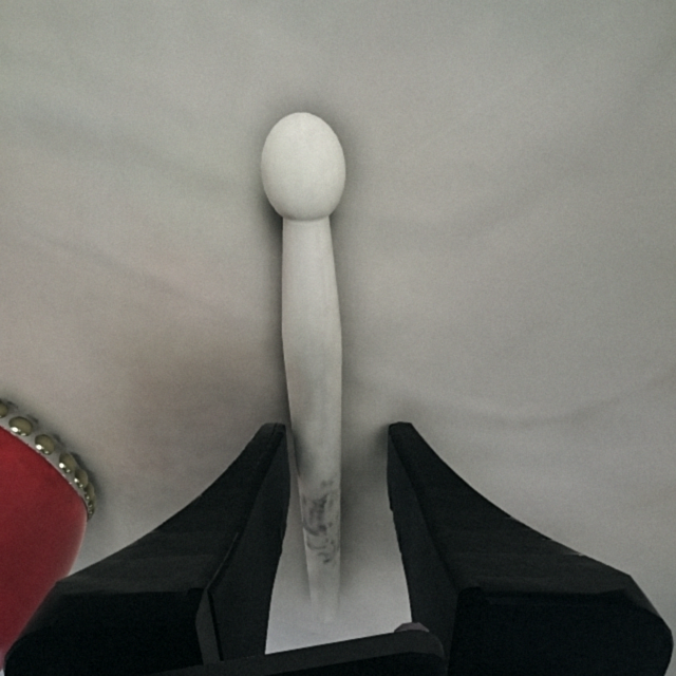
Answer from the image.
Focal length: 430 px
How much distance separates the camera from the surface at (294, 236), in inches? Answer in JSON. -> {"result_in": 3.1}
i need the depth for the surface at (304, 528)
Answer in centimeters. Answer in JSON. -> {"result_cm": 15.3}
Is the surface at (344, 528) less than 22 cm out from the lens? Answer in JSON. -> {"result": true}
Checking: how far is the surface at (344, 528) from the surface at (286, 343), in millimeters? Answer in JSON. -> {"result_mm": 109}
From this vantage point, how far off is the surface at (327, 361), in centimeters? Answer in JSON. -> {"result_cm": 9.7}
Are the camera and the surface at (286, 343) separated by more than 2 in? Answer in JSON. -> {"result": true}
